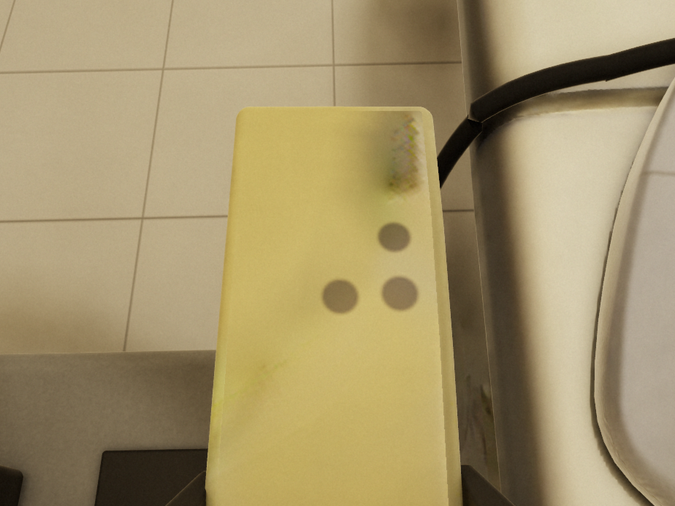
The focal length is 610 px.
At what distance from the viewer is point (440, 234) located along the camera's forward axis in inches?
4.69

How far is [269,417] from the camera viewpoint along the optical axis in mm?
102

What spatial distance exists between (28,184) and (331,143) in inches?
46.65

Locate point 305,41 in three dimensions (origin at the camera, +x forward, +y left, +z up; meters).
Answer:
(1.308, 0.068, 0.452)

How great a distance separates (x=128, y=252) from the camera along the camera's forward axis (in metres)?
1.090

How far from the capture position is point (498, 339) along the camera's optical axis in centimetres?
16.8

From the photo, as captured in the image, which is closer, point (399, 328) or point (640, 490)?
point (399, 328)

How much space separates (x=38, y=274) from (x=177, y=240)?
0.244 meters

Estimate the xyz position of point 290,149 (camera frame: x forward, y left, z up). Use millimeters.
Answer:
(128, 10, 22)

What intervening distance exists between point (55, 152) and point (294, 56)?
0.515m

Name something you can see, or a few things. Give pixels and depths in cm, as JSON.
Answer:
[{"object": "yellow block", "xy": [315, 401], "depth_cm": 10.4}, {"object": "black cable", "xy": [462, 133], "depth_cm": 19.4}]

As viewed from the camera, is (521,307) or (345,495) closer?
(345,495)

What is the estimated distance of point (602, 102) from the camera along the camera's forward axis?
0.627ft

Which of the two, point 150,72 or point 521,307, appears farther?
point 150,72

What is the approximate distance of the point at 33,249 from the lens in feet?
3.595

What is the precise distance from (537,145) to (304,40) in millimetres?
1209

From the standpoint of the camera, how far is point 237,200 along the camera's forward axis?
122mm

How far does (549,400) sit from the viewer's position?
0.151 meters
